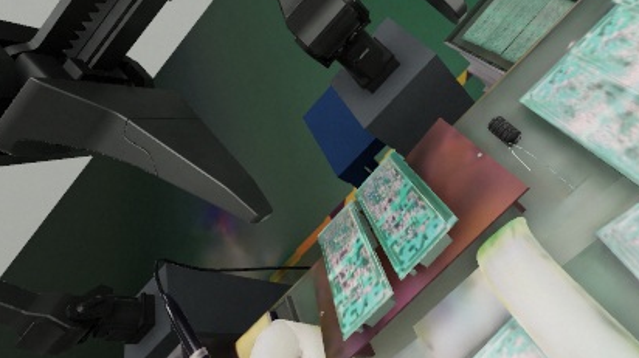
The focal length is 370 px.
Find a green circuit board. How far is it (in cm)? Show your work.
Position in the image: (404, 199)
Opposite edges: (378, 238), (431, 189)
Apparent span = √((431 − 378)² + (238 − 189)²) = 72 px
Physical span ≈ 7.0 cm
Distance = focal length × physical span / apparent span = 370 × 7.0 / 72 = 36.0 cm
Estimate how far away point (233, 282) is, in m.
0.80
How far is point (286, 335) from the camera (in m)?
0.41
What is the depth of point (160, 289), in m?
0.43
